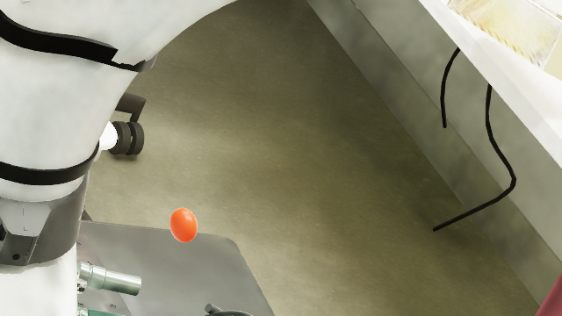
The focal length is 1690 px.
Q1. Distance of the spot at (363, 287) from camera < 200cm?
1: Yes
2: No
A1. 2: No

Q2. the spot at (387, 231) or the spot at (102, 50) nearer to camera
1: the spot at (102, 50)
2: the spot at (387, 231)
A2. 1: the spot at (102, 50)

Q3. Estimate how far from the lens the spot at (263, 189) is.
1: 666cm
2: 316cm
A3. 2: 316cm

Q4. From the camera, how far is the spot at (503, 303)?
1: 317cm
2: 634cm
A4. 1: 317cm

Q5. What's the distance from my viewpoint to the spot at (205, 226)?
1: 297cm
2: 165cm
3: 91cm
A5. 1: 297cm

Q6. If I'm looking through this camera, how far away is the spot at (299, 258)?
1: 301cm
2: 3022cm
3: 1401cm
4: 649cm
A6. 1: 301cm

Q7. What distance separates the spot at (205, 226) from the spot at (503, 303)?
1: 544cm
2: 261cm
3: 126cm
4: 60cm
A7. 4: 60cm

Q8. what is distance between the spot at (299, 258) and the spot at (263, 189)
1: 10cm
2: 2cm
3: 20cm
4: 5cm
A8. 3: 20cm

